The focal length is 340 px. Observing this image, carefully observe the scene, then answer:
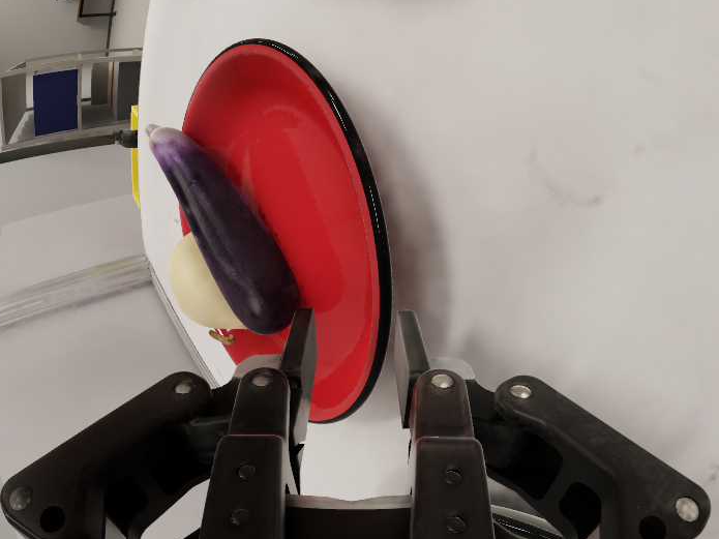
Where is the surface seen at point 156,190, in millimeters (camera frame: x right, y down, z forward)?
(-322, -123, 473)

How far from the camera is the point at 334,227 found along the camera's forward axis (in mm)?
182

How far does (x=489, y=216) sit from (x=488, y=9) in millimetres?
82

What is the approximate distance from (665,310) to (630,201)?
40mm

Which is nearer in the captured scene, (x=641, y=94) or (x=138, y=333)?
(x=641, y=94)

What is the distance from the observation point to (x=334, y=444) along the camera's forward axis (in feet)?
0.868

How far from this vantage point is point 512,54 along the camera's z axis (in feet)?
0.321

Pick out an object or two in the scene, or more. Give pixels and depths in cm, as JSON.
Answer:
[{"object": "purple eggplant", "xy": [212, 222], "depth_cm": 20.4}]

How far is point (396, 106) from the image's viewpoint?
0.458 feet

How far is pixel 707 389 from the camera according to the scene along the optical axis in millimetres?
73

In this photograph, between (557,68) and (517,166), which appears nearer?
(557,68)

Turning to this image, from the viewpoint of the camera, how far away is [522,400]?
6.6cm

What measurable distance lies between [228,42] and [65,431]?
2.422 feet

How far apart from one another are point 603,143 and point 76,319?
1.016 metres

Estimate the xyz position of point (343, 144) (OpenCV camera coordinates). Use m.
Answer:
(-0.006, -0.045, 0.119)

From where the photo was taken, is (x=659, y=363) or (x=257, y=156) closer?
(x=659, y=363)

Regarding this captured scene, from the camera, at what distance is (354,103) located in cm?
15.6

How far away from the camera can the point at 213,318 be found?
232 mm
